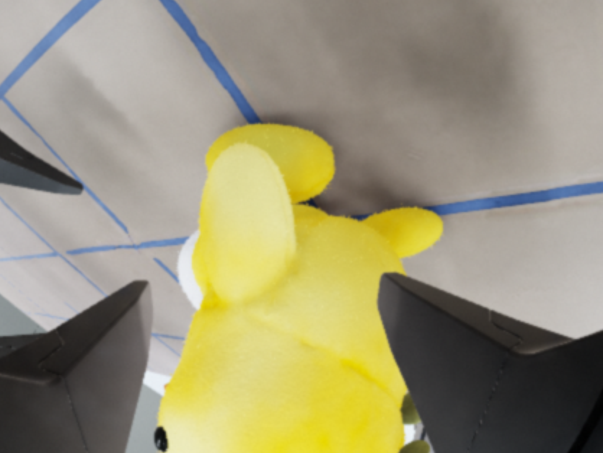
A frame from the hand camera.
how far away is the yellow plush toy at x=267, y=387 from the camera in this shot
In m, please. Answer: 0.158 meters, roughly.
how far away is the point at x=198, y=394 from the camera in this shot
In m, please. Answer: 0.162 meters, roughly.
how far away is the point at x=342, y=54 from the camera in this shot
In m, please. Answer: 0.228 meters, roughly.
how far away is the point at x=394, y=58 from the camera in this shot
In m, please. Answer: 0.220 meters, roughly.
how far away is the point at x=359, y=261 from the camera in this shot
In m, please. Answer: 0.202 meters, roughly.
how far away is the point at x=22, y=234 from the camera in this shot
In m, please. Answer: 0.612 meters, roughly.
